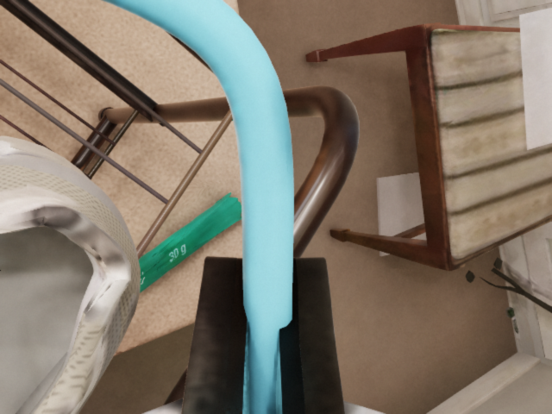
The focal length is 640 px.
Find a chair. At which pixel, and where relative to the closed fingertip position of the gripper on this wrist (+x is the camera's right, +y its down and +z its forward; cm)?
(450, 103), offset (34.5, -21.8, 115.0)

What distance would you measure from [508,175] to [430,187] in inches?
7.18

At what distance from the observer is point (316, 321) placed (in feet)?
0.271

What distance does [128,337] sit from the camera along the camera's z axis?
63.2 cm

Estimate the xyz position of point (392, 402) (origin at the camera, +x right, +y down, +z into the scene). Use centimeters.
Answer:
(34.4, 57.6, 187.3)

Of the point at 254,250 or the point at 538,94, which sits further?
the point at 538,94

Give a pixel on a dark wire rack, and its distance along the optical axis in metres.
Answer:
(211, 109), 0.373 metres

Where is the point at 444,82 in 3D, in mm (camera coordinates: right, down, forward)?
(329, -243, 1241)

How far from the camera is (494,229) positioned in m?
1.351

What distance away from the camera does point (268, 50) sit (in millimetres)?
1550

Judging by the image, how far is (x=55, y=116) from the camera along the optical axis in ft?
1.889

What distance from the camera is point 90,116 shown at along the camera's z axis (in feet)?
1.939

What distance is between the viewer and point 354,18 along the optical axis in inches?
65.66

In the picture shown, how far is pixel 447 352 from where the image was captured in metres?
1.966

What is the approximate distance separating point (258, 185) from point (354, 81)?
1662 millimetres

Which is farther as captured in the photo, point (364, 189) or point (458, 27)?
point (364, 189)

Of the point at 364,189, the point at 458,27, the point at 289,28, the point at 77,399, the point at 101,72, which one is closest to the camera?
the point at 77,399

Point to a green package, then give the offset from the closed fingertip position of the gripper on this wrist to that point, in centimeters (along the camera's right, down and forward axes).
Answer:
(180, 240), offset (-9.3, 1.8, 52.9)

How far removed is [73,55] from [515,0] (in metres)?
1.529
